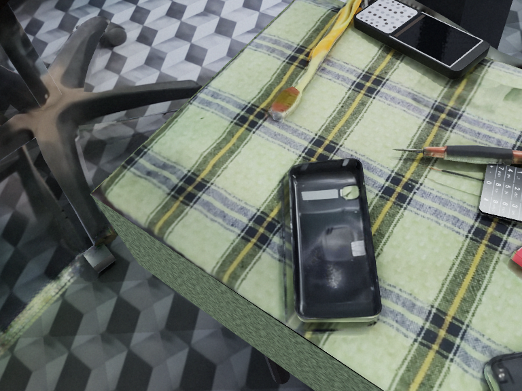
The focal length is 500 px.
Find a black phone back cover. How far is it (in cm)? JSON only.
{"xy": [333, 241], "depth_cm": 34.9}
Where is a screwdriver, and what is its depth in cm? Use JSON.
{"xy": [486, 152], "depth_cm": 36.6}
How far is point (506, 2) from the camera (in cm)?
75.7
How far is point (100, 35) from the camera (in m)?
1.24
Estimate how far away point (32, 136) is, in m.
1.02
